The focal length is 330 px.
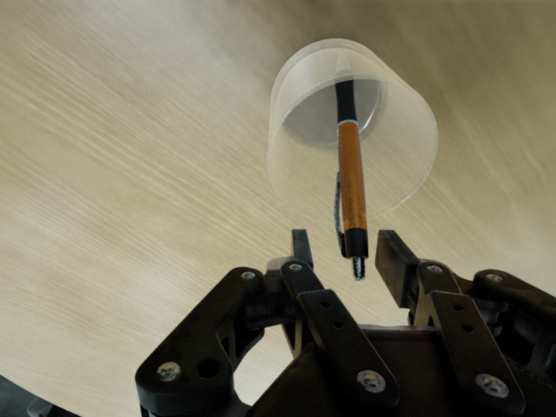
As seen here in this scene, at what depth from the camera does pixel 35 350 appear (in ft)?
1.455

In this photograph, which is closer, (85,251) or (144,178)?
(144,178)

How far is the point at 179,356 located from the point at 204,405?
1.4 centimetres

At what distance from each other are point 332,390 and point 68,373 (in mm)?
565

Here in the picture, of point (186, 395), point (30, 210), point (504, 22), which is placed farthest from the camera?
point (30, 210)

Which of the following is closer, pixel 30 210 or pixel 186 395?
pixel 186 395

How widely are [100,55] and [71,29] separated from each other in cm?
2.1

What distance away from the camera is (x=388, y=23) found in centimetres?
20.6

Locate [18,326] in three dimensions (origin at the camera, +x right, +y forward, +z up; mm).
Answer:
(-342, 408, -156)

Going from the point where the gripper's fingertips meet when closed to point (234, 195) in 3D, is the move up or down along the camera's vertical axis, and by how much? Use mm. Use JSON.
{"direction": "up", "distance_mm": 31}

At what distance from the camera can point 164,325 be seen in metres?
0.403

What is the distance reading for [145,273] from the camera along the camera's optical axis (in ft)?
1.132

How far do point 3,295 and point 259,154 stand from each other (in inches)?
14.25

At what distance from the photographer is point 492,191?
28.3cm

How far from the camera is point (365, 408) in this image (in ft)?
0.226

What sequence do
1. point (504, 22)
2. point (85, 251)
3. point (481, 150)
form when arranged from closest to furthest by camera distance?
point (504, 22)
point (481, 150)
point (85, 251)

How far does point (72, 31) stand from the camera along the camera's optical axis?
204mm

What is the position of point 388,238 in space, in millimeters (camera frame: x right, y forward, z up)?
(52, 158, -14)

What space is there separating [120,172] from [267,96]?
5.52 inches

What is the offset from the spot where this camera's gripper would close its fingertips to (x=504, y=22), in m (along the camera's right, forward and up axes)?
(0.105, 0.033, 0.133)

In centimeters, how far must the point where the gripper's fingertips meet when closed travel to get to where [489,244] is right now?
22.0

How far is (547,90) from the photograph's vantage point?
9.17 inches

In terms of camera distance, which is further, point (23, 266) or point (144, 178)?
point (23, 266)

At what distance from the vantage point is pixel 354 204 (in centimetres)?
17.1

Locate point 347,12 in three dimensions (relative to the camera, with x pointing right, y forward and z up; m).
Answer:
(0.042, 0.202, 0.120)

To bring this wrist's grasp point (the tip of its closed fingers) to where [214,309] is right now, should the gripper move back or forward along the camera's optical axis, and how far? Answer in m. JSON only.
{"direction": "back", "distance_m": 0.073}

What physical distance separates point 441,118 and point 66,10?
0.262 meters
